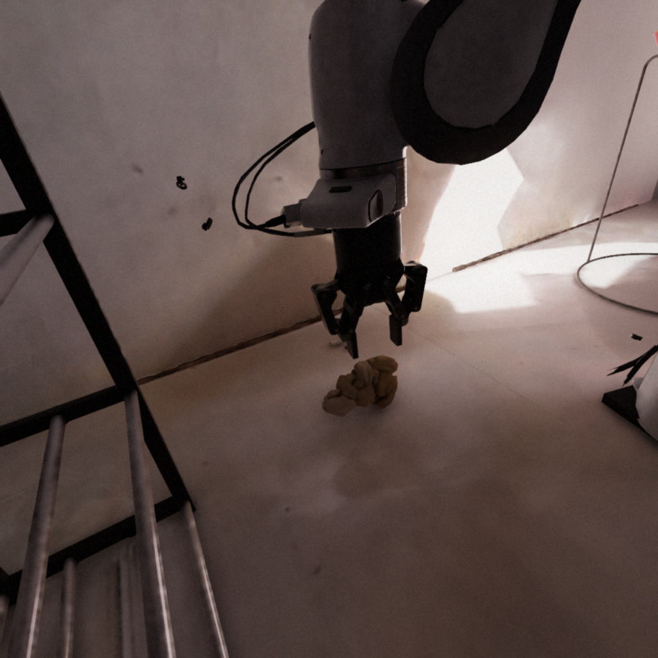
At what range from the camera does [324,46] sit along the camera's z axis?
0.299 meters

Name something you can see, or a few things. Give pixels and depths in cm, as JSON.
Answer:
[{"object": "thin dark circular hoop", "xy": [616, 302], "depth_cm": 73.0}]

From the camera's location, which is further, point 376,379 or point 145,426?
point 376,379

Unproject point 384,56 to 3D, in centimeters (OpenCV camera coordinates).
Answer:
(4.5, -22.2, 29.9)

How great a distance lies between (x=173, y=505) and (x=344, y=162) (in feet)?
1.333

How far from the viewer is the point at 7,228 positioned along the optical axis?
0.253 meters

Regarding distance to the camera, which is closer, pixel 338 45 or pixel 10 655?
pixel 10 655

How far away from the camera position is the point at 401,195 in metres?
0.361

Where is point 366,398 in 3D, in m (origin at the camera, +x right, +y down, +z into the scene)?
(0.053, 0.099, 0.521)

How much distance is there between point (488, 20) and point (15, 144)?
0.986 ft

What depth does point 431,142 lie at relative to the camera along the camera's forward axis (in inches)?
9.88

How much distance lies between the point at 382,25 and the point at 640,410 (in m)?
0.522

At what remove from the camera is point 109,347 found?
0.314 m

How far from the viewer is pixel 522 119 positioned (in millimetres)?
236

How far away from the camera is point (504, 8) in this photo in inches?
8.04

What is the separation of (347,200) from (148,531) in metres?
0.278

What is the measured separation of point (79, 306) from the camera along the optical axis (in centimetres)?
29.1

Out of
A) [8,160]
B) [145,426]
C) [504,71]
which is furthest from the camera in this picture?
[145,426]
